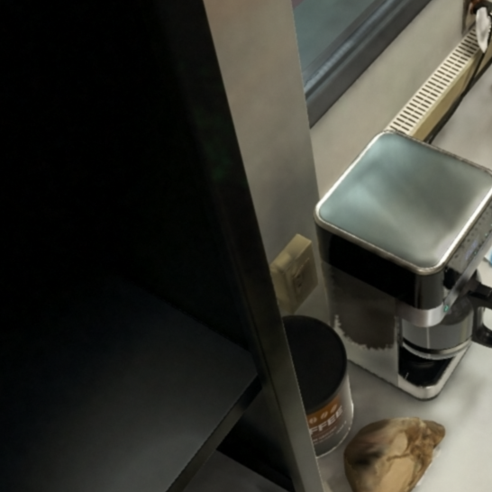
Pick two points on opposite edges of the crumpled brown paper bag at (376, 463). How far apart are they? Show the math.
Actual size ≈ 11.5 cm
Edges: (347, 444), (413, 488)
Size in the image = √((413 - 347)² + (488 - 444)²) = 79 px
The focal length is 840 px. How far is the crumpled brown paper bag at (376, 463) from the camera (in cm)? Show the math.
Depth = focal length × actual size / size in the image = 840 × 11.5 / 79 = 122.3 cm
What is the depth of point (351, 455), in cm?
123.0
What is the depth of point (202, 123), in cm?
44.6
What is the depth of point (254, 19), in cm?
99.2
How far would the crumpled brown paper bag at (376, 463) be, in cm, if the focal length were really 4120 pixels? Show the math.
Depth = focal length × actual size / size in the image = 4120 × 11.5 / 79 = 599.7 cm
